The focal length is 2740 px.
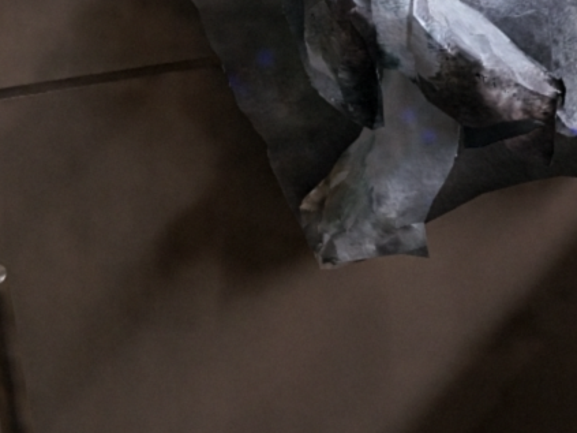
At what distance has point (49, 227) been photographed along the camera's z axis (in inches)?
39.33

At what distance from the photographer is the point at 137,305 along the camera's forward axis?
1031 mm

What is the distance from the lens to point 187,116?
978 mm

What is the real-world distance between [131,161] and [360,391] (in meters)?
0.16

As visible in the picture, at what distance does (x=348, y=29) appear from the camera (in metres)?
0.86

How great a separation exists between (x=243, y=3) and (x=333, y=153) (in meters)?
0.07

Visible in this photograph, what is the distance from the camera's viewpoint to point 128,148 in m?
0.98

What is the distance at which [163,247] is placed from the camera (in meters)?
1.01

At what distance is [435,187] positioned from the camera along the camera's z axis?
91.9cm

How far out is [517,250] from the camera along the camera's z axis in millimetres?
1049

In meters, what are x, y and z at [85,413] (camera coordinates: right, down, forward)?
(-0.079, 0.076, 1.062)

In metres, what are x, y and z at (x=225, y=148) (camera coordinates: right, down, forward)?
(-0.023, -0.025, 0.990)

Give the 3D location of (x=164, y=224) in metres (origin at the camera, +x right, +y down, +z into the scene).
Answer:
(-0.046, 0.003, 1.008)

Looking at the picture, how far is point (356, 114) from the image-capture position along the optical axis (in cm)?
88.3
